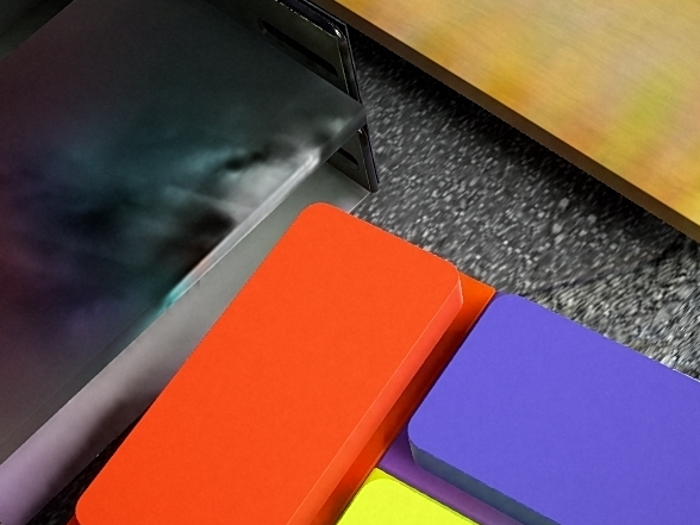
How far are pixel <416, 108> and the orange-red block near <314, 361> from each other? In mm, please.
The estimated distance from the orange-red block near <314, 361> to pixel <416, 108> is 289 mm.
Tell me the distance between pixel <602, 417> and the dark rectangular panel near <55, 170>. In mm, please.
The Euclidean distance from pixel <602, 417> to the dark rectangular panel near <55, 170> measures 323 mm.
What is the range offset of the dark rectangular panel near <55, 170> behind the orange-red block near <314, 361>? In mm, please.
The camera's distance to the dark rectangular panel near <55, 170> is greater than its distance to the orange-red block near <314, 361> by 148 mm.
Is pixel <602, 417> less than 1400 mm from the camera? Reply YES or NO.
YES.
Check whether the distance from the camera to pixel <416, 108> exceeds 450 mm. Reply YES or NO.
YES.
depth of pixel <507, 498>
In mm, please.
The camera is separated from pixel <507, 498> by 622 mm.
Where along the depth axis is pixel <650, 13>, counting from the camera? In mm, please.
From where the picture was taken, pixel <650, 13> is about 866 mm away.
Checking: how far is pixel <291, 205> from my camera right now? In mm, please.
From where the picture was taken, pixel <291, 205> is about 891 mm away.
